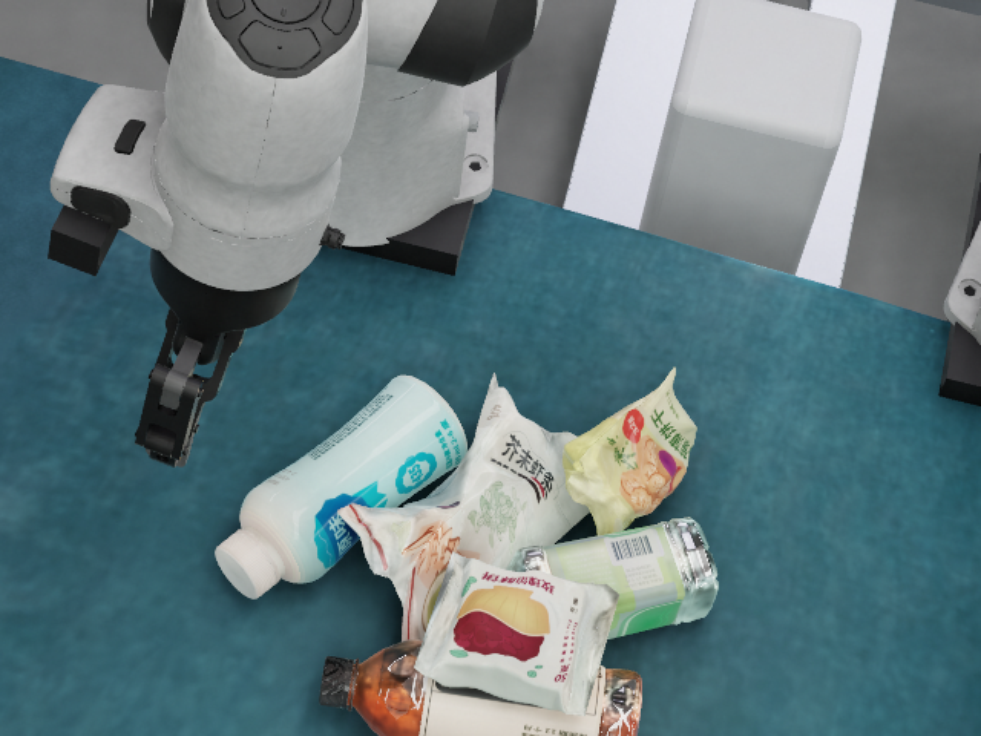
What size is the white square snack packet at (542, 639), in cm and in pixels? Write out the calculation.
Real span ≈ 10.4 cm
Opposite edges: (432, 614), (603, 653)
Span in pixels = √((603 − 432)² + (653 − 614)²) = 175 px
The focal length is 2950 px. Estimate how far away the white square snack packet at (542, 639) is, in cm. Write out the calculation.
Distance = focal length × real span / span in pixels = 2950 × 10.4 / 175 = 175.3 cm
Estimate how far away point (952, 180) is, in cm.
295.8
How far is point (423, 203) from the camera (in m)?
1.93
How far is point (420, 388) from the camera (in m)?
1.84
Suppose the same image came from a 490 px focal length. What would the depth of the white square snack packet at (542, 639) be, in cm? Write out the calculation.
Distance = focal length × real span / span in pixels = 490 × 10.4 / 175 = 29.1 cm
